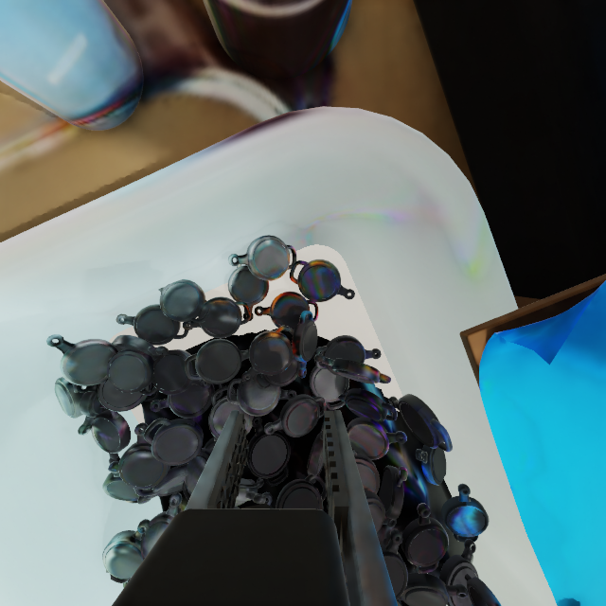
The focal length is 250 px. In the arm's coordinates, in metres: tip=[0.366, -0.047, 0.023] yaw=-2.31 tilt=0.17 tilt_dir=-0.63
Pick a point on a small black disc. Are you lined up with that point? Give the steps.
Small black disc: pixel (134, 359)
Where the gripper would land: (294, 373)
Gap right in the image ≈ -0.089 m
Gap up in the image ≈ 0.020 m
Image right, in the arm's axes = (cos(yaw), sin(yaw)) = (cos(-2.31), sin(-2.31)) = (-0.674, -0.739)
Image up, in the arm's axes = (-sin(yaw), cos(yaw)) = (0.739, -0.674)
Move = gap right × image right + gap up × image up = -0.089 × (-0.674, -0.739) + 0.020 × (0.739, -0.674) = (0.075, 0.052) m
Goal = tip + move = (0.366, -0.047) + (0.075, 0.052) = (0.441, 0.005) m
Length of the move = √(0.075² + 0.052²) = 0.091 m
Lined up (within 0.02 m)? 0.091 ≥ 0.02, so no
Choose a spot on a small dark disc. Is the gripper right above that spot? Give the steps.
Small dark disc: pixel (309, 343)
Where the gripper would land: (294, 373)
Gap right in the image ≈ 0.010 m
Gap up in the image ≈ 0.027 m
Image right, in the arm's axes = (cos(yaw), sin(yaw)) = (cos(-2.31), sin(-2.31)) = (-0.674, -0.739)
Image up, in the arm's axes = (-sin(yaw), cos(yaw)) = (0.739, -0.674)
Move = gap right × image right + gap up × image up = 0.010 × (-0.674, -0.739) + 0.027 × (0.739, -0.674) = (0.013, -0.026) m
Goal = tip + move = (0.366, -0.047) + (0.013, -0.026) = (0.379, -0.073) m
Length of the move = √(0.013² + (-0.026)²) = 0.029 m
Lined up (within 0.02 m)? 0.029 ≥ 0.02, so no
